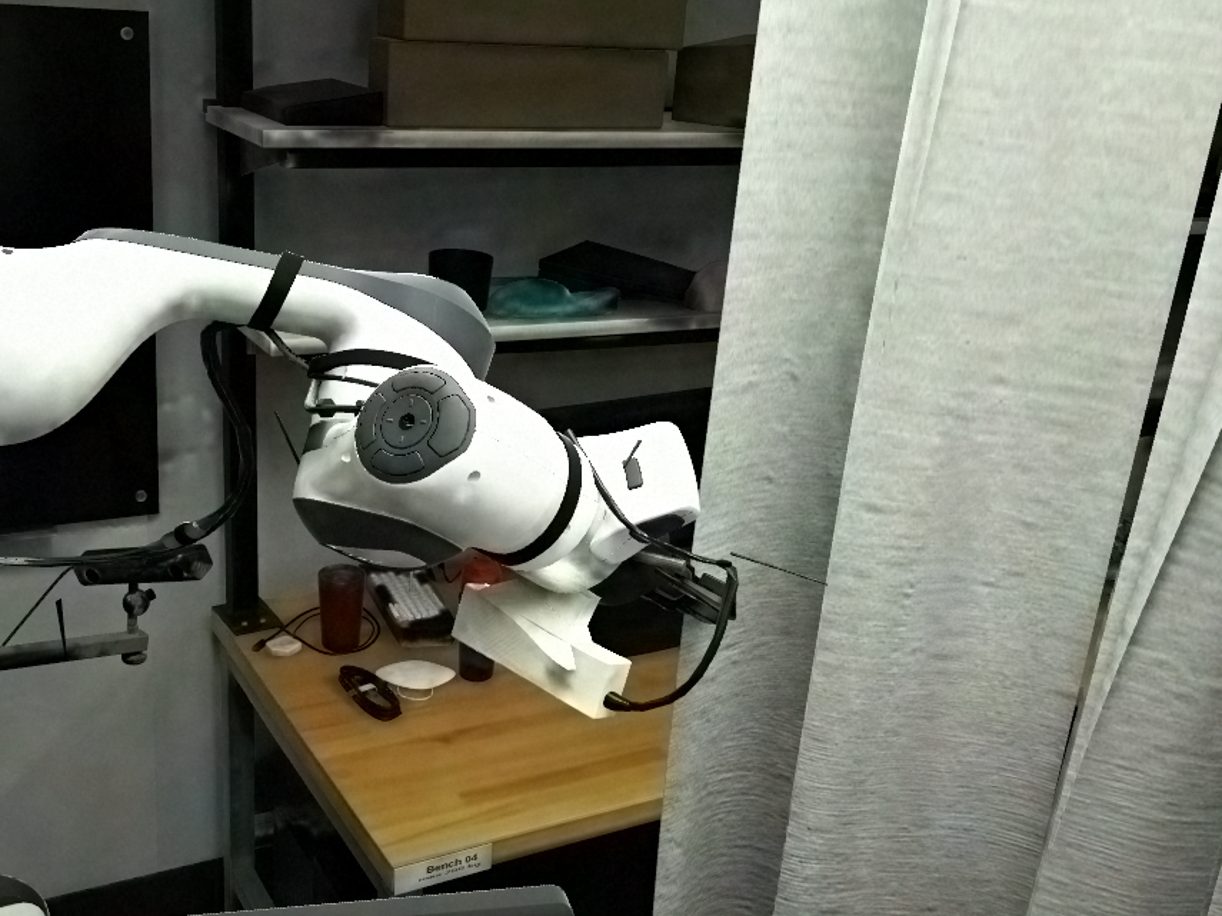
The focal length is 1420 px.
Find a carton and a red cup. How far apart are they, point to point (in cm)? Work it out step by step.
Carton: pixel (602, 12), depth ≈ 240.1 cm
Red cup: pixel (340, 589), depth ≈ 256.8 cm
Offset across the image ≈ 109.7 cm
Depth offset = 256.8 - 240.1 = 16.7 cm
Distance = √(offset across the image² + depth offset²) = √(109.7² + 16.7²) = 111.0 cm
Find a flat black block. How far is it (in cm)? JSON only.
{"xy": [326, 96], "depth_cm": 225.8}
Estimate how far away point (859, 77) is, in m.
0.955
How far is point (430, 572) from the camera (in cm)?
289.0
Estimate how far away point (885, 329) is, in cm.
88.6
